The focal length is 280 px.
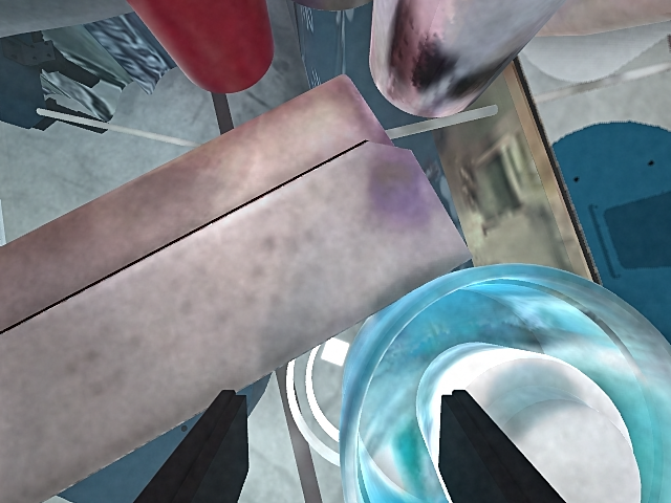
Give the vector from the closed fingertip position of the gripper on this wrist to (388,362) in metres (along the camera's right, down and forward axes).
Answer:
(0.019, -0.005, 0.037)

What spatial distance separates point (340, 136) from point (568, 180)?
0.101 m

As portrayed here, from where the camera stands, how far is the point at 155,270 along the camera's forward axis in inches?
3.69

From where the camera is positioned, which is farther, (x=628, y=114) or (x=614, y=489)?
(x=628, y=114)

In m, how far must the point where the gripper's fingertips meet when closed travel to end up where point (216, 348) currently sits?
0.048

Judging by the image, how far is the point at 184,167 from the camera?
10.9cm

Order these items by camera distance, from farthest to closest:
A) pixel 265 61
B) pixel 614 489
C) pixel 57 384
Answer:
pixel 265 61, pixel 57 384, pixel 614 489

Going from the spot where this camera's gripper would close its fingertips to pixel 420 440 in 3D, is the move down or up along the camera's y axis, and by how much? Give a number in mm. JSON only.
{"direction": "down", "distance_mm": 25}

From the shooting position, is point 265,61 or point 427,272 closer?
point 427,272

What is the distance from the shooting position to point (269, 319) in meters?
0.094

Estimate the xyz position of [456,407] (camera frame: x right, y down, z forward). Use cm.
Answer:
(3.0, 3.9, 6.9)

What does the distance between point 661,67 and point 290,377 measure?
0.161 meters

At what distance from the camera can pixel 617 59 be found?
3.67 inches

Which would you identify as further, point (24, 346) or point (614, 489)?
point (24, 346)

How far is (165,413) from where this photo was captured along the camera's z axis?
0.298 feet

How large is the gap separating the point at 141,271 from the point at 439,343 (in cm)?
11.4

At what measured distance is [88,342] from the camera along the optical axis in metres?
0.092

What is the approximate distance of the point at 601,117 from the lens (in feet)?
0.337

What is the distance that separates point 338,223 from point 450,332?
2.60 inches

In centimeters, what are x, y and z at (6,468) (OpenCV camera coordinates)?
(-10.4, 6.9, 8.8)

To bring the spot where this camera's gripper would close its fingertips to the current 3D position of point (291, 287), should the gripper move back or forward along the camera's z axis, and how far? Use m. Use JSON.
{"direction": "forward", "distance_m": 0.018}

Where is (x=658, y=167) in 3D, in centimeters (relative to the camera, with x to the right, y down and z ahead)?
(10.4, -2.7, 9.0)

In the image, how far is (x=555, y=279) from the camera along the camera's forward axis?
76 mm

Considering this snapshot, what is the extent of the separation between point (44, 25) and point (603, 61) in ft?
0.783

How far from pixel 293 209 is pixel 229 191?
29 mm

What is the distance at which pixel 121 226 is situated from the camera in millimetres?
105

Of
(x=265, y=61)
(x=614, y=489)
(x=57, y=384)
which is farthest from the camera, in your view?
(x=265, y=61)
